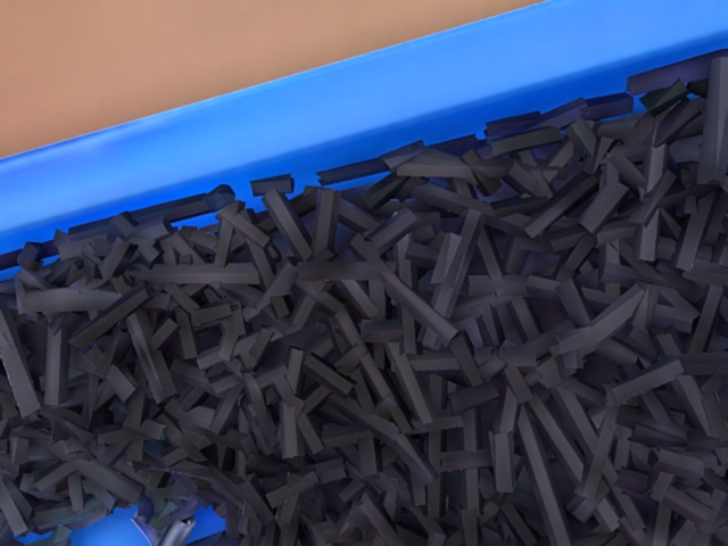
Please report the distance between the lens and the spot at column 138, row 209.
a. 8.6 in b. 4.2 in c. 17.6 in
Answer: b
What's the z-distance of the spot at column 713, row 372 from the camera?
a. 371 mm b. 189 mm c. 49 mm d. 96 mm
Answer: d
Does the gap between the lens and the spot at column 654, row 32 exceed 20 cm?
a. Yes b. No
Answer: b
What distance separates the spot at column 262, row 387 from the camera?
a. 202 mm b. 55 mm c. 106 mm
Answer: c
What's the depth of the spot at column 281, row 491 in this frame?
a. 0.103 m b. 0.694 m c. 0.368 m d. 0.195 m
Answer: a
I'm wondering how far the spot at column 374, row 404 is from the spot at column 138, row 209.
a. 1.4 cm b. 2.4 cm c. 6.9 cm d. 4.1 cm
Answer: d
